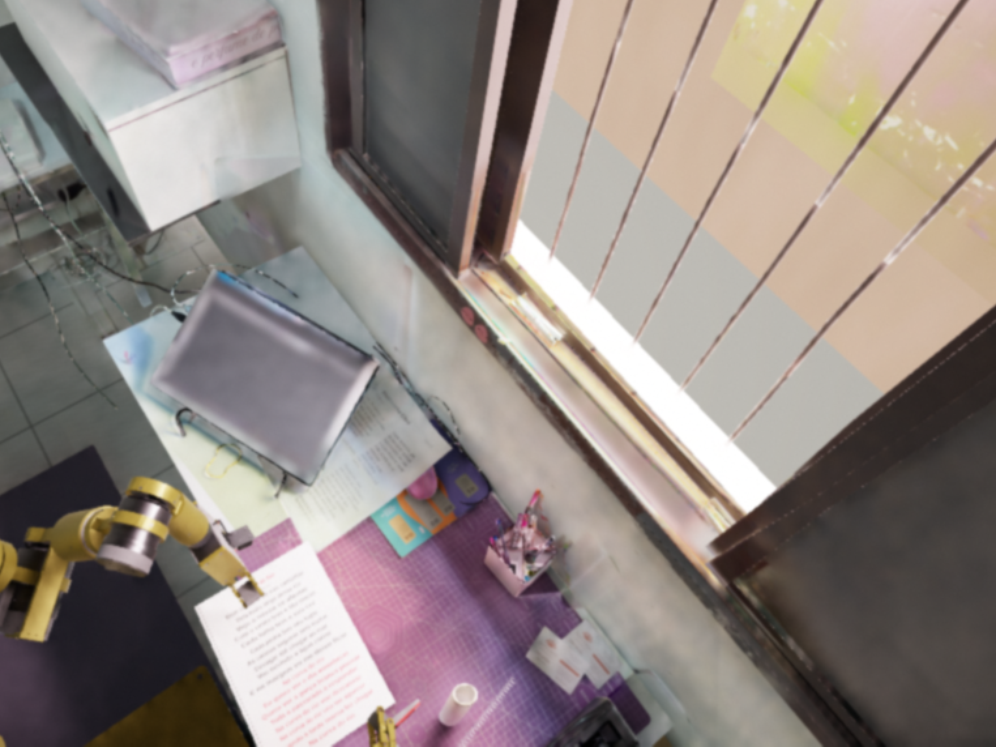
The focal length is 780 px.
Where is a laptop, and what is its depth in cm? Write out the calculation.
Location: (296, 426)
Opposite edges: (180, 326), (347, 425)
Size in the image = √((347 - 180)² + (425 - 326)²) = 194 px
Physical size ≈ 36.7 cm
Distance = focal length · physical size / size in the image = 780 · 36.7 / 194 = 147.6 cm
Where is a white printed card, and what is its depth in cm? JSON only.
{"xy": [556, 654], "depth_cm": 127.6}
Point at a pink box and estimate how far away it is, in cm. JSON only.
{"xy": [178, 12], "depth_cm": 117.6}
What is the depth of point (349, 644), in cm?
126.1
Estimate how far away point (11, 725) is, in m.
1.815
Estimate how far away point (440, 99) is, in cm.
98.5
